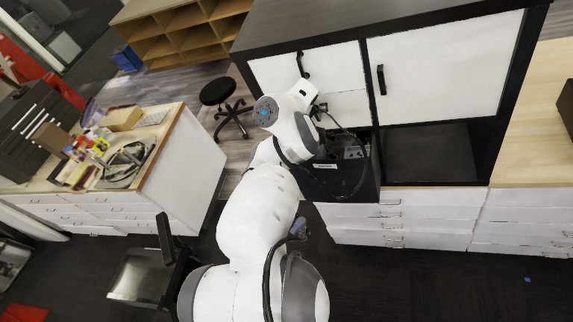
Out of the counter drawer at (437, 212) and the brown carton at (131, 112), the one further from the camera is the brown carton.
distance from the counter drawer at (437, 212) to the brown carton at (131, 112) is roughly 220 centimeters
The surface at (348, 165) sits 101 centimeters from the camera.
